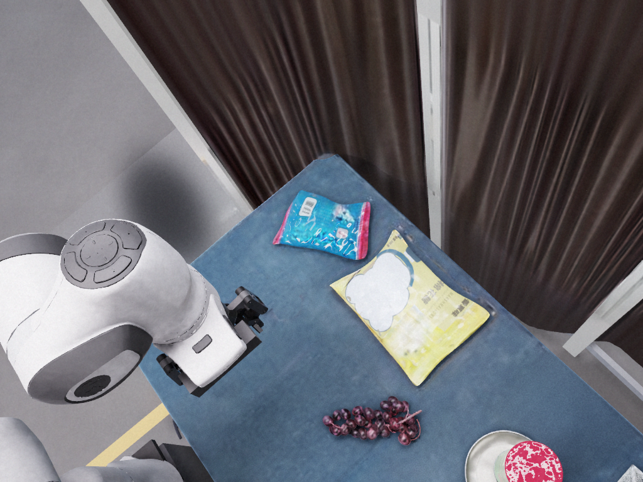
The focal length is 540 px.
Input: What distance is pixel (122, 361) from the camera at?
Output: By my estimate, pixel (122, 361) is 19.3 inches from the camera.
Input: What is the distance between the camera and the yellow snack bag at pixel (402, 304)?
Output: By my estimate, the yellow snack bag at pixel (402, 304) is 38.8 inches from the camera.
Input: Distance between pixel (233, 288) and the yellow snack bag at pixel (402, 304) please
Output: Measured in 3D, the distance from pixel (233, 288) to the yellow snack bag at pixel (402, 304) is 13.9 inches.
